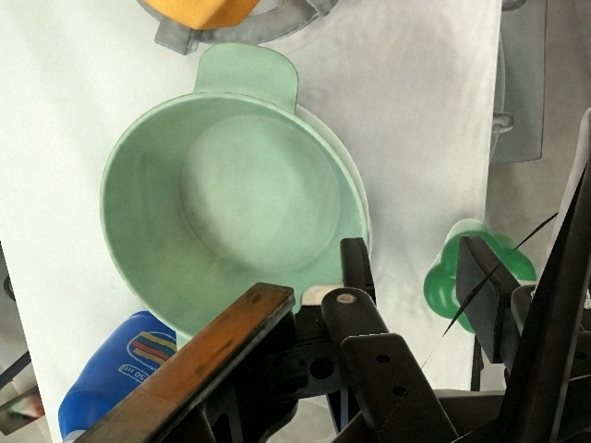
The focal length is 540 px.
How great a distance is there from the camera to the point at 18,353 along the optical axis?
155.9cm

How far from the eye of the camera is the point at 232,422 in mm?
105

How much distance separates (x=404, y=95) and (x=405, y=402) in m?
0.21

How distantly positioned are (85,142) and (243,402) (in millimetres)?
251

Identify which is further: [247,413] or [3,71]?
[3,71]

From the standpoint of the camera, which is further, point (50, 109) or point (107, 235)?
point (50, 109)

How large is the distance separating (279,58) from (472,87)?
0.11 meters

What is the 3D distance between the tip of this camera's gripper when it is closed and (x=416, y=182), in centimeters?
12.4

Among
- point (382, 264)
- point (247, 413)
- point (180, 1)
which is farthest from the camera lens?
point (382, 264)

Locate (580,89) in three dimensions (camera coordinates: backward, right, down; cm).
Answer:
(-106.5, 55.9, -26.0)

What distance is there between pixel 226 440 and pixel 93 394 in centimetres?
18.6

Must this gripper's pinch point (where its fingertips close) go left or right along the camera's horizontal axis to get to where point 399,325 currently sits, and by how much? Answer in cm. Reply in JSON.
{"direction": "right", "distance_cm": 2.5}

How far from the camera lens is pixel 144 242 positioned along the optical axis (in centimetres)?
26.5

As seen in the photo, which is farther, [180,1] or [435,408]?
[180,1]

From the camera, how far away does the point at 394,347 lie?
0.323 ft

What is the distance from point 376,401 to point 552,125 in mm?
1152

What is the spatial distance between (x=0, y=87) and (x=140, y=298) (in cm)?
16.5

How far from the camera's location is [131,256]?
0.839 ft

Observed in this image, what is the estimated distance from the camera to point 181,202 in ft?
0.91

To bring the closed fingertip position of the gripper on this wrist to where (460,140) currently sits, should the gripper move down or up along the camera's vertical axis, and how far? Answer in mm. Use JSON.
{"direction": "up", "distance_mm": 53}

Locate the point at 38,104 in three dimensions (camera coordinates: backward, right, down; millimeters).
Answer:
(-316, -150, -68)

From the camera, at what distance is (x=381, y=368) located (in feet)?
0.30

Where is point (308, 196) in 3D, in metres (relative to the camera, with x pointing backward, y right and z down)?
(-0.261, 0.006, -0.012)

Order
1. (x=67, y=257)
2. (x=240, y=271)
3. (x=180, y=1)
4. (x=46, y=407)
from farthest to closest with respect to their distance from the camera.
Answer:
(x=46, y=407), (x=67, y=257), (x=240, y=271), (x=180, y=1)

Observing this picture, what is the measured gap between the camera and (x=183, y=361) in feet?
0.33

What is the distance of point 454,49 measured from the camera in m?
0.26

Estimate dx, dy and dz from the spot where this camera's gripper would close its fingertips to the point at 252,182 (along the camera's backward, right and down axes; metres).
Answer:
(-0.093, -0.057, -0.032)
